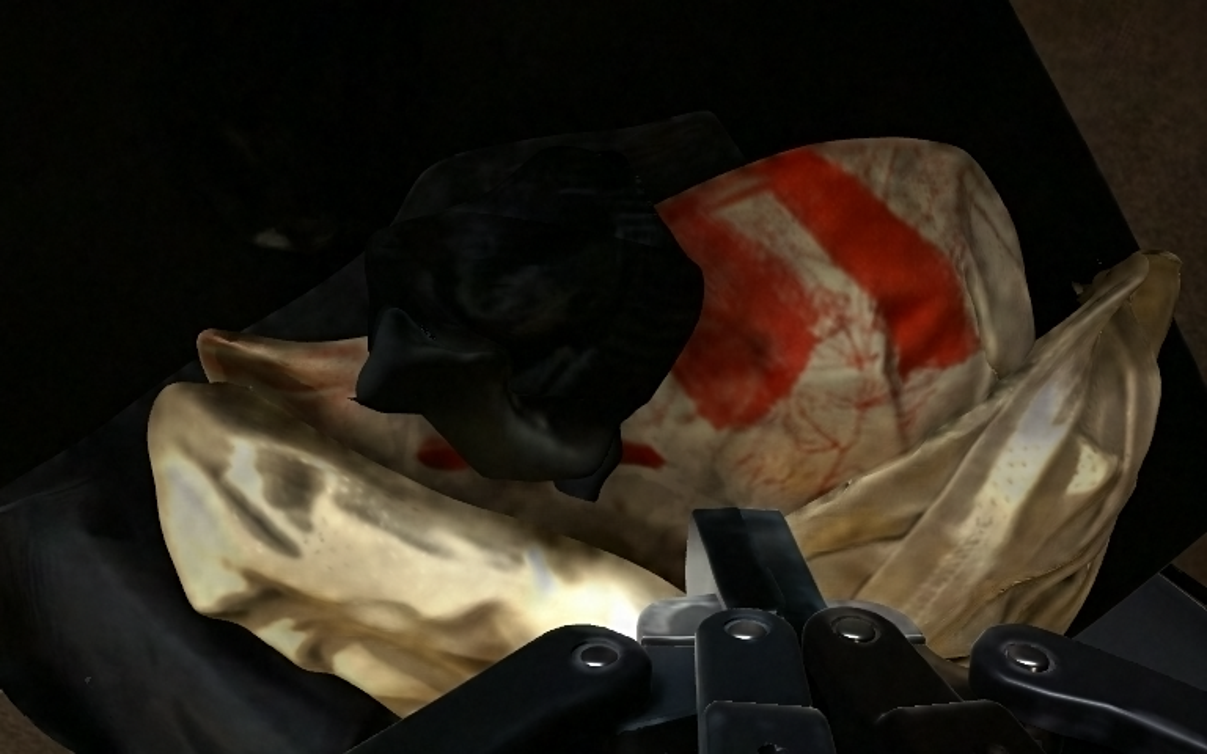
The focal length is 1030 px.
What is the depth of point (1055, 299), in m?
0.387
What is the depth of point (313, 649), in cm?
26.9
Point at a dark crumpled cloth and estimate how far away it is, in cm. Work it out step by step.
Position in the image: (593, 277)
Edge pixels: (444, 437), (606, 151)
Apparent size = √((606 - 444)² + (437 - 151)²) = 329 px
True size ≈ 8.5 cm
Distance = focal length × true size / apparent size = 1030 × 8.5 / 329 = 26.6 cm
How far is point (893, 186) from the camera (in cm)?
29.0
